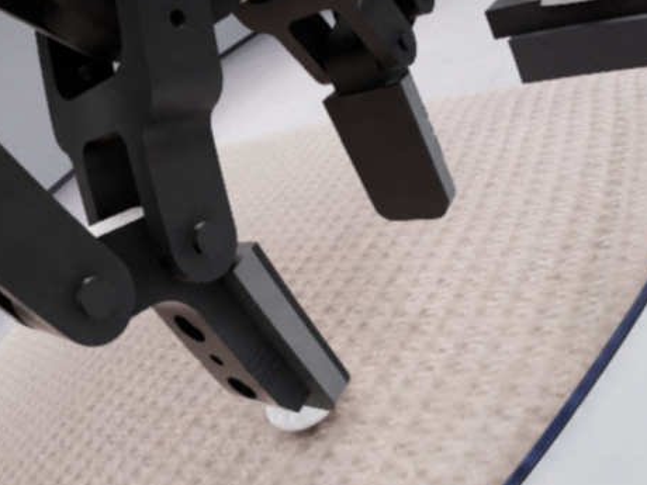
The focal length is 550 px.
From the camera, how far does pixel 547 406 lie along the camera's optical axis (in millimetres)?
137

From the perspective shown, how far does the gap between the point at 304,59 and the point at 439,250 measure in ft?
0.384

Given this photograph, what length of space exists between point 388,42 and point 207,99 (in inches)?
2.16

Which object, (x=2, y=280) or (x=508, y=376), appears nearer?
(x=2, y=280)

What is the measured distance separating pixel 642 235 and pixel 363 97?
0.113 meters

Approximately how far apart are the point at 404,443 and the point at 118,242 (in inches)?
4.41

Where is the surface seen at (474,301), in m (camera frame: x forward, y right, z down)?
(0.186, 0.052, 0.021)

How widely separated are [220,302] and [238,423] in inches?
4.93

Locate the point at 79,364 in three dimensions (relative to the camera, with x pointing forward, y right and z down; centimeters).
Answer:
(30.0, -14.5, 7.0)

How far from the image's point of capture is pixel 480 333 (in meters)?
0.172

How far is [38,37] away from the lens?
8.2 centimetres

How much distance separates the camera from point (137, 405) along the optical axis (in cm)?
23.7

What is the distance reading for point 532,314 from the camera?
0.549 feet

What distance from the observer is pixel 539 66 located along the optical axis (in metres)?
0.396

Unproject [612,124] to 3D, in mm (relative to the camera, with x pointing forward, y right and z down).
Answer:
(230, 135, -57)

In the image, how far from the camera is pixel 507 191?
229 mm

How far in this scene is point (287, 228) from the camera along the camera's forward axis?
303 millimetres

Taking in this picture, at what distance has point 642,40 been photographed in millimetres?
332

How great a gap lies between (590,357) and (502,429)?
33 mm
